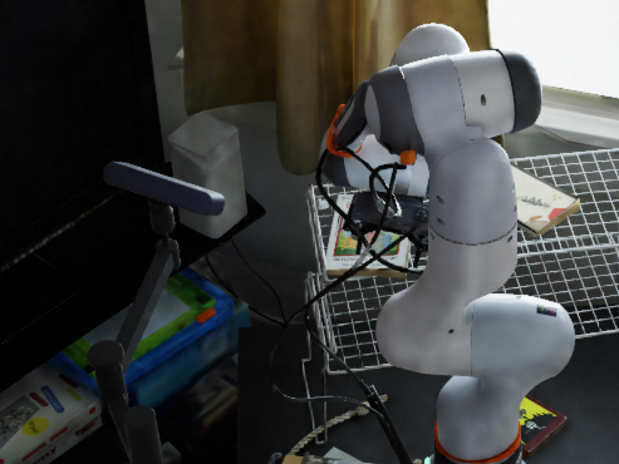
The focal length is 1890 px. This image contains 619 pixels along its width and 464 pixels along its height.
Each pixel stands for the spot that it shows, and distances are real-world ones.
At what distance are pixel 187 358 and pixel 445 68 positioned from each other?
4.545ft

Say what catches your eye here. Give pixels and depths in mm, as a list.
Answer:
- white wire shelf (558, 251): 3022 mm

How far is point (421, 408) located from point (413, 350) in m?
0.88

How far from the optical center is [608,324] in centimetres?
343.0

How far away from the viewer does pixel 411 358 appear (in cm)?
244.2

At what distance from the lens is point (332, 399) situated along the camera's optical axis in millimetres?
2504

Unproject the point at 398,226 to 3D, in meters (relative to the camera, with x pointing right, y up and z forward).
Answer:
(0.131, 0.008, 2.793)

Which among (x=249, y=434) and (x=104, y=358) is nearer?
(x=104, y=358)

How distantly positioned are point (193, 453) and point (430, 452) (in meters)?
0.68

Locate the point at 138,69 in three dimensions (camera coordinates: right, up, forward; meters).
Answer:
(-0.309, 0.294, 3.426)

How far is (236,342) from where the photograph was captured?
11.980ft

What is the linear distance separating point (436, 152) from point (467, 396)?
15.18 inches

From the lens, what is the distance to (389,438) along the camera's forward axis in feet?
8.36

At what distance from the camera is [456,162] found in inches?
89.35

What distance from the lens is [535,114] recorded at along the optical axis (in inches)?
91.39

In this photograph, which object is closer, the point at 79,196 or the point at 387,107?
the point at 387,107

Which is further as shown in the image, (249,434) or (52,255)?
(52,255)

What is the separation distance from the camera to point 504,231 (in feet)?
7.58
